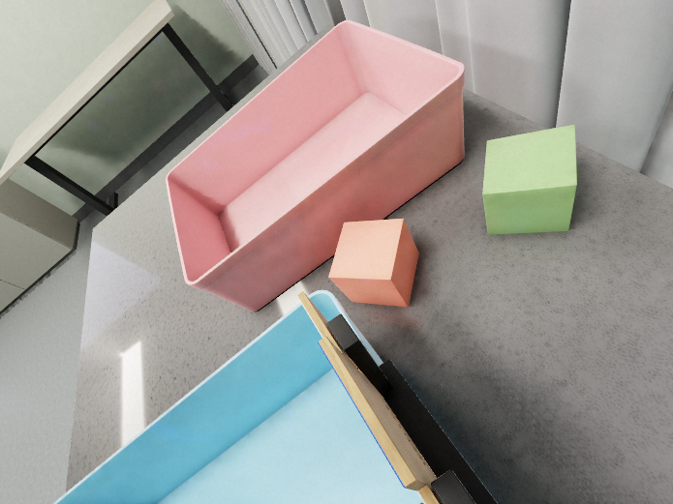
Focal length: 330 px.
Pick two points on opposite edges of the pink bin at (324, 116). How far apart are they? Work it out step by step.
True span ≈ 34.5 cm
Opposite edges: (179, 254), (449, 57)
Span in the image = √((449 − 179)² + (254 − 57)²) = 334 px
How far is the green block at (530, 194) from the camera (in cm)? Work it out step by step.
True span ≈ 8.4 cm
Opposite edges: (527, 133), (532, 232)
Span in the image = √((532 − 527)² + (232 − 133)²) = 99 px
Distance = focal length × true span ÷ span in the image = 330 × 8.4 ÷ 99 = 28.0 cm
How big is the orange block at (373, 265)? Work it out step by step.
True span ≈ 8.6 cm
Opposite edges: (366, 302), (382, 219)
Span in the image = √((382 − 366)² + (302 − 219)²) = 85 px
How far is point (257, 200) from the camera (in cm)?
52.5
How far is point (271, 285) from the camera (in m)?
0.392
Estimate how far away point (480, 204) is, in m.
0.337
